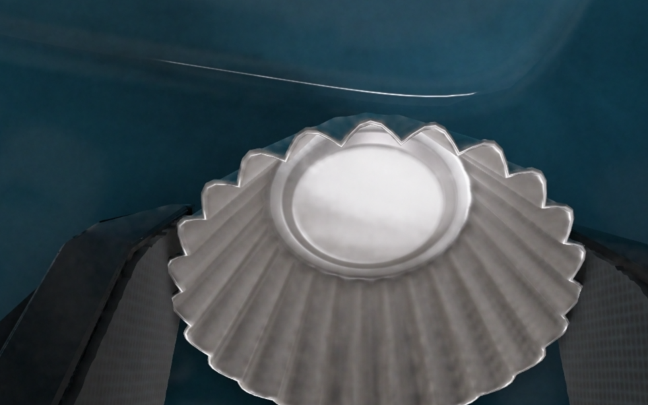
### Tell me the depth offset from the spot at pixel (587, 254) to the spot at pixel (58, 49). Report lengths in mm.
Approx. 90 millimeters

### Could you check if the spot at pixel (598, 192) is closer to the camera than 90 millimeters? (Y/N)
N

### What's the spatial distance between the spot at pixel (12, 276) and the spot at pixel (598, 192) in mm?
Approx. 127 millimeters

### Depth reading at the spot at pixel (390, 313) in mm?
Approx. 114 millimeters

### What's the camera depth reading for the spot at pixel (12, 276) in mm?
Approx. 140 millimeters

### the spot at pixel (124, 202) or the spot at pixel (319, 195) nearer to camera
The spot at pixel (319, 195)

